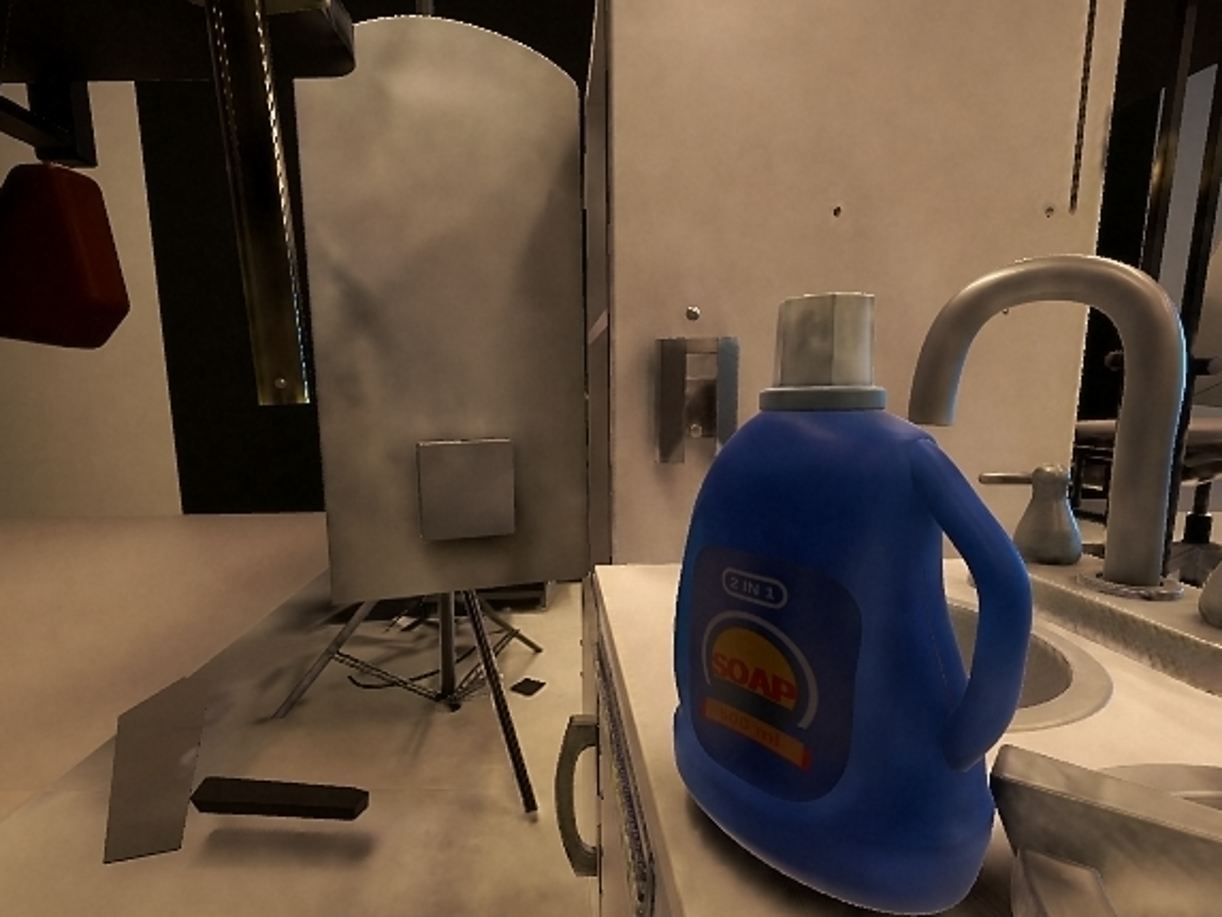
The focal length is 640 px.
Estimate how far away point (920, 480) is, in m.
0.12
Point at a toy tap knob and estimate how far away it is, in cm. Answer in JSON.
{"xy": [1058, 527], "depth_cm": 31.8}
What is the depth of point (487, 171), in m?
0.58
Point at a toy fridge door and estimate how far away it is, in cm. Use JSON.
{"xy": [402, 327], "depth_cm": 57.6}
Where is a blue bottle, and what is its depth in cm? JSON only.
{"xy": [854, 628], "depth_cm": 12.1}
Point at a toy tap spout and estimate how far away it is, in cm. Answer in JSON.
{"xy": [1161, 325], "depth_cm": 26.0}
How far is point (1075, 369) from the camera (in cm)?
39.1
